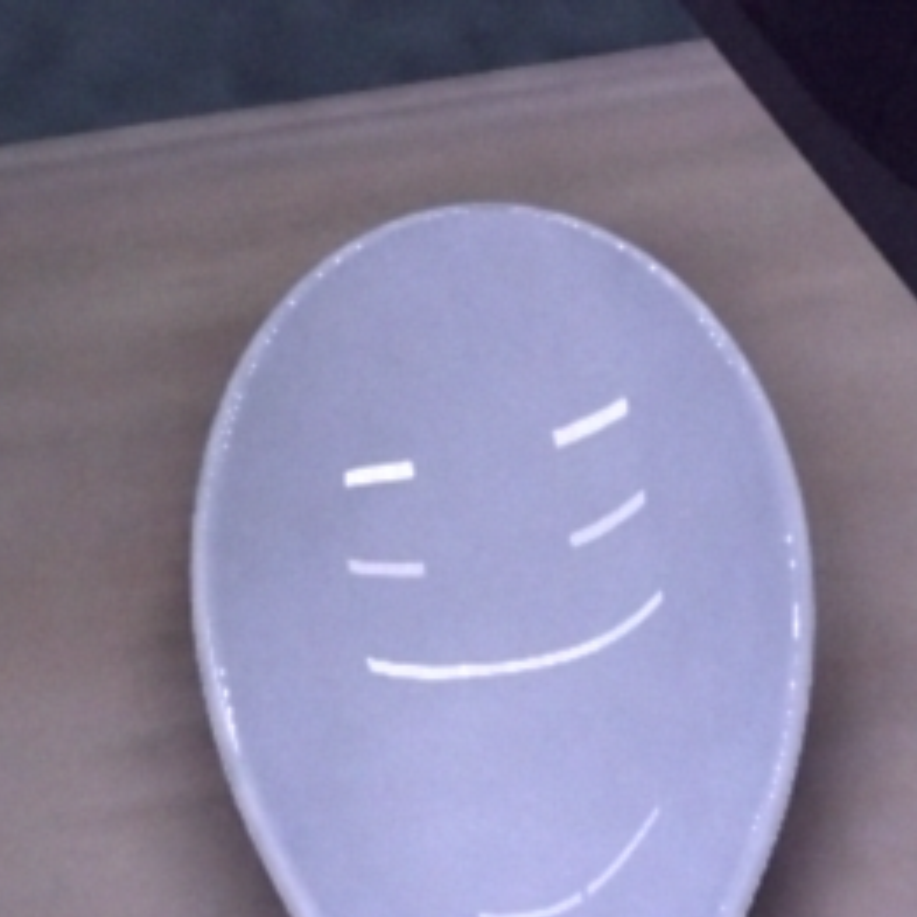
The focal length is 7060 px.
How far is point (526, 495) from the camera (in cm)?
47.5
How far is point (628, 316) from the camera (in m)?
0.47
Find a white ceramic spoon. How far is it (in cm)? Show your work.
Position in the image: (547, 817)
Edges: (235, 801), (787, 801)
Size in pixels = 787 - 235 = 552 px
Actual size ≈ 3.6 cm
Depth = focal length · actual size / size in pixels = 7060 · 3.6 / 552 = 46.0 cm
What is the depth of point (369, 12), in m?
1.37
